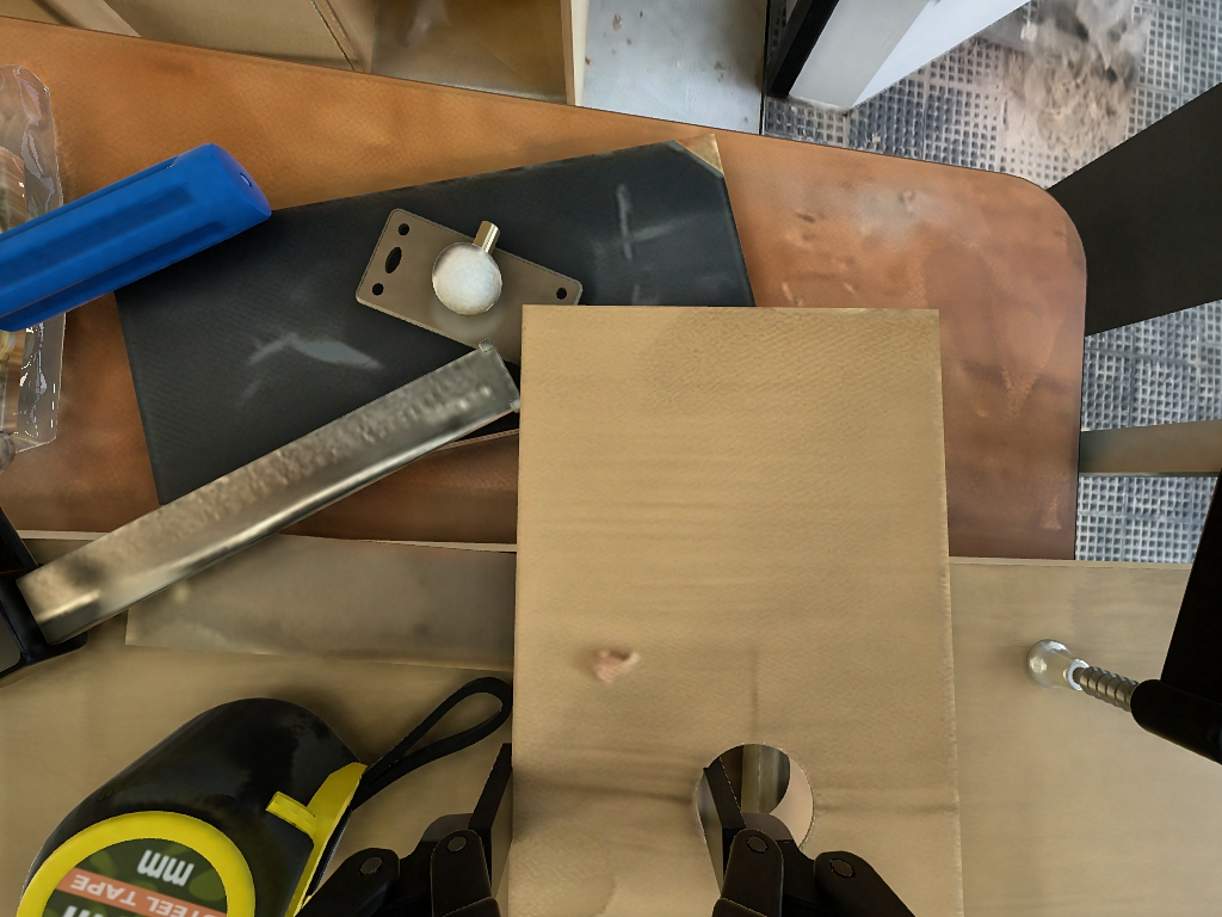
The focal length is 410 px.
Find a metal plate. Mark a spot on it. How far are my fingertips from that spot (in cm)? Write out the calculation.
Where the fingertips would meet: pixel (608, 763), depth ≈ 15.2 cm
Metal plate: pixel (477, 275), depth ≈ 15.2 cm
Ahead = object depth - fingertip depth = 15.2 - 15.2 = 0.0 cm
Right of the fingertips ≈ -4.8 cm
Down from the fingertips ≈ -17.9 cm
Distance = sqrt(ahead^2 + right^2 + down^2) = sqrt(0.0^2 + (-4.8)^2 + (-17.9)^2) = 18.5 cm
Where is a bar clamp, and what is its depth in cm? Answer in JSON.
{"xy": [78, 599], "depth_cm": 13.8}
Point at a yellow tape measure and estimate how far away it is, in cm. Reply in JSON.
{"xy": [229, 793], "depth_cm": 11.1}
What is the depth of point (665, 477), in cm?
14.0
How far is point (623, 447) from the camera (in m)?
0.140
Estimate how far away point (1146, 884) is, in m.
0.174
